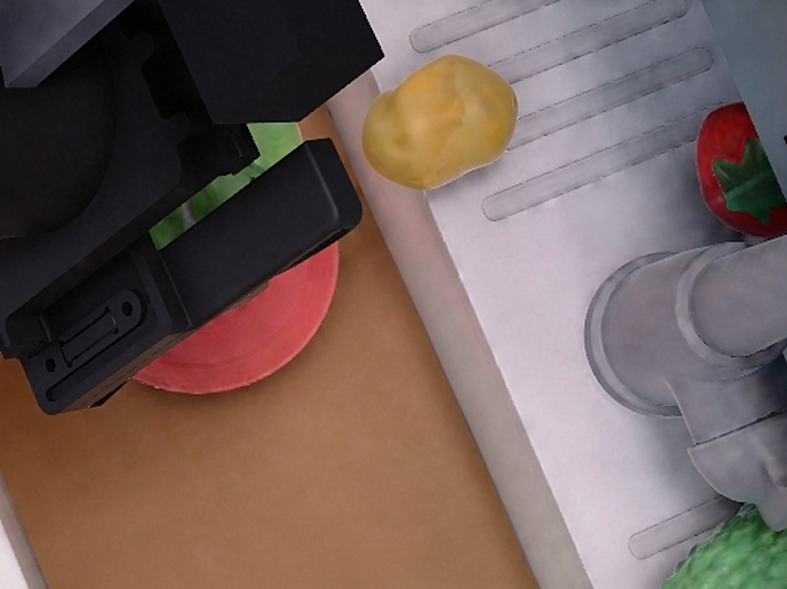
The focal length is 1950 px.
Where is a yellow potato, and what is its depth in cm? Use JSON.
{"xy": [424, 143], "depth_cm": 54.5}
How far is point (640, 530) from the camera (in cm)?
57.0
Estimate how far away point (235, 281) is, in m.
0.440
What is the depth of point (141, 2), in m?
0.424
